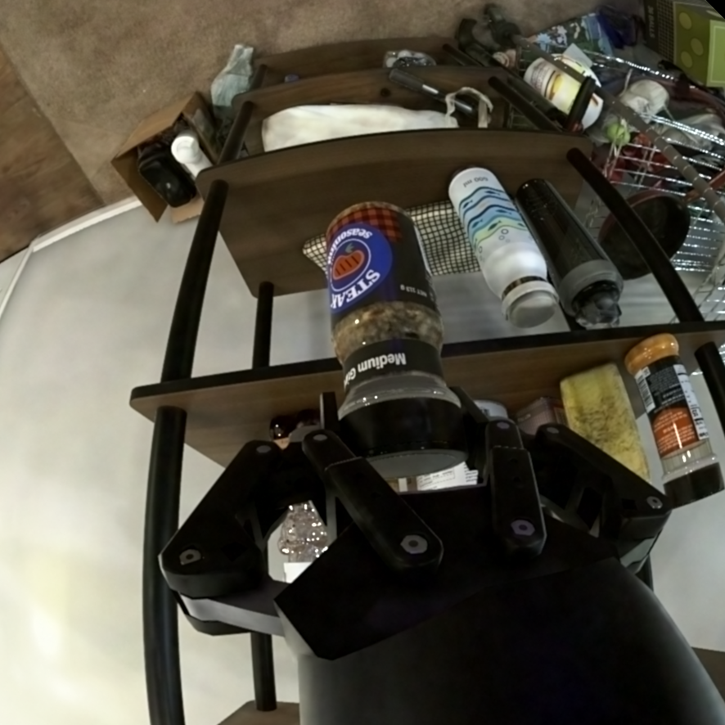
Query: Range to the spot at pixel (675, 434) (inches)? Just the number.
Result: 8.5
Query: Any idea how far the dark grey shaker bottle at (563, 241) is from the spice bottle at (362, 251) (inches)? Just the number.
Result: 15.2
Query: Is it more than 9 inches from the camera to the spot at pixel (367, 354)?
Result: No
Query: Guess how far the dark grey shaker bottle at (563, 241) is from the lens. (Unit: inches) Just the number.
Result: 16.8
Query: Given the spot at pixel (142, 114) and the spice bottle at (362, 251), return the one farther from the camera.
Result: spot at pixel (142, 114)
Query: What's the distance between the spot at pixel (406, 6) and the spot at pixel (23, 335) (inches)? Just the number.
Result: 61.0
